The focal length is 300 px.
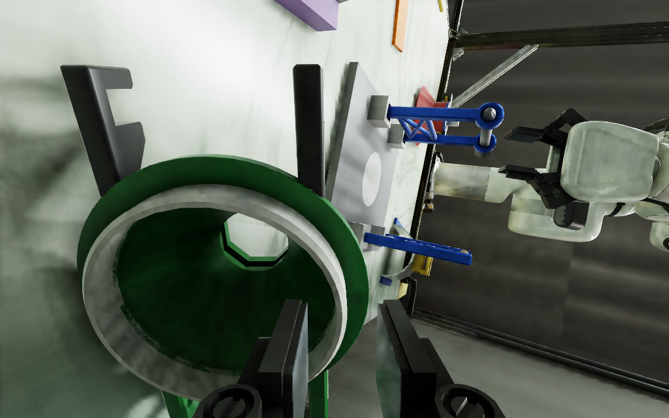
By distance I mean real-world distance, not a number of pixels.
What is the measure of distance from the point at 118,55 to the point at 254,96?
8.7 centimetres

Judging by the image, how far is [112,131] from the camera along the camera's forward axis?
0.109m

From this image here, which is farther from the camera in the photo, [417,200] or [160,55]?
[417,200]

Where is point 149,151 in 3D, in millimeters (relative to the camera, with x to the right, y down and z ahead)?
(-91, -28, 149)

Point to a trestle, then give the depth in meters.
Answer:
(424,116), 0.352 meters

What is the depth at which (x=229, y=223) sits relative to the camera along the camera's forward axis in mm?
207

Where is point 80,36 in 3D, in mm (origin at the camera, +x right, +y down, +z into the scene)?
(-98, -67, 117)

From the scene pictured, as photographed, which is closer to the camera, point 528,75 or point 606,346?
point 606,346

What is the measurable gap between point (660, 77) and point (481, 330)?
3.814 ft

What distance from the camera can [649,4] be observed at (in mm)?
1225

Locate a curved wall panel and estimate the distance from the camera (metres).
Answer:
(413, 266), 0.610 metres

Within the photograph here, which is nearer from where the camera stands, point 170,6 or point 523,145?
point 170,6

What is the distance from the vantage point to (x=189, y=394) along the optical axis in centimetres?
13.7

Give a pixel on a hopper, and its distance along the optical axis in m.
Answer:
(163, 259), 0.149 m

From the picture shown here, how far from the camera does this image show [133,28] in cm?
13.4

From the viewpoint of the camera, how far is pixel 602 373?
3.115ft

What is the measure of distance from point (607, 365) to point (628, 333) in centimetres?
13.1

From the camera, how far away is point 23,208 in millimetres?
111

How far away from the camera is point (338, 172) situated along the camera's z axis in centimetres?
32.3

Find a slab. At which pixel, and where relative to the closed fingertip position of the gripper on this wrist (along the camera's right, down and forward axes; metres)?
(366, 175), offset (0.039, -0.090, 0.296)

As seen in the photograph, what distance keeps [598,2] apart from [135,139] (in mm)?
1882

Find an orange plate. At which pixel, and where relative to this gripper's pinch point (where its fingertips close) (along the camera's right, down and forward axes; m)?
(399, 8), offset (0.089, -0.327, 0.322)
